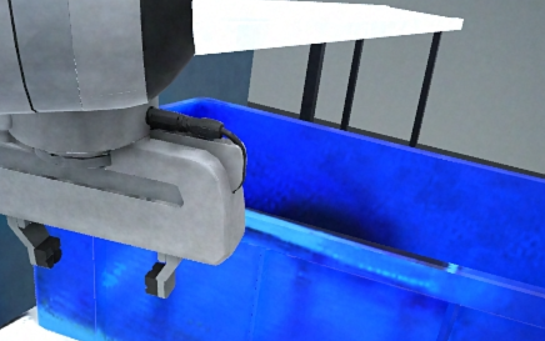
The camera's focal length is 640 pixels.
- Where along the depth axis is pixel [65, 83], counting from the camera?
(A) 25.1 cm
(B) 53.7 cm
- A
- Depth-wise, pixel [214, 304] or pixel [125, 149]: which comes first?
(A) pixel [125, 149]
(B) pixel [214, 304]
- A
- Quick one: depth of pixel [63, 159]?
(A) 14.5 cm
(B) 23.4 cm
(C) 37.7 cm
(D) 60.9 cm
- C
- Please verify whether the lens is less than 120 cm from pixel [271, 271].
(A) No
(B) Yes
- B
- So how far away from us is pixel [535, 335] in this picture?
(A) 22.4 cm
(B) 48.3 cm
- B
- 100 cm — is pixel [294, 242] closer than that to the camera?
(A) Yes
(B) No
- A
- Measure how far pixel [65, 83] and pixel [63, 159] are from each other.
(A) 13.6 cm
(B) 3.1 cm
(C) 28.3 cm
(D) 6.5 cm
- A
